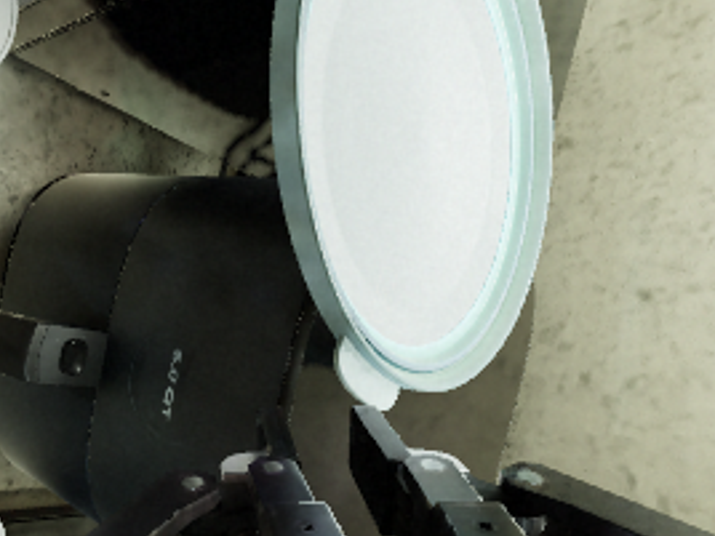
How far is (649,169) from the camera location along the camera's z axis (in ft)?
1.567

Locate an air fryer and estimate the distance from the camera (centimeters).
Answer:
[49,289], 32.2 centimeters

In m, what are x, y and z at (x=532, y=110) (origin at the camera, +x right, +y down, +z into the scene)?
(0.079, -0.076, 0.359)

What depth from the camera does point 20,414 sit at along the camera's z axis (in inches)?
12.46

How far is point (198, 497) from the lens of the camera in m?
0.100

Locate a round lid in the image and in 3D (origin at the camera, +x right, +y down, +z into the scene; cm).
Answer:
(433,286), at (2.8, 1.6, 29.4)

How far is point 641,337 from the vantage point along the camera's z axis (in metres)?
0.447

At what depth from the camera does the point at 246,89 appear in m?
0.371

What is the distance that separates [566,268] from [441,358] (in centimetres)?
23.0

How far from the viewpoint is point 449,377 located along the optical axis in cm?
27.7

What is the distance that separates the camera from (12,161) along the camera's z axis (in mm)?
373

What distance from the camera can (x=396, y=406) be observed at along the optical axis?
29.4 cm

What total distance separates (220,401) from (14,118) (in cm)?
29.5

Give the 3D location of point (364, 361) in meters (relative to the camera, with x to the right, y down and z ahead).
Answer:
(-0.003, 0.040, 0.217)
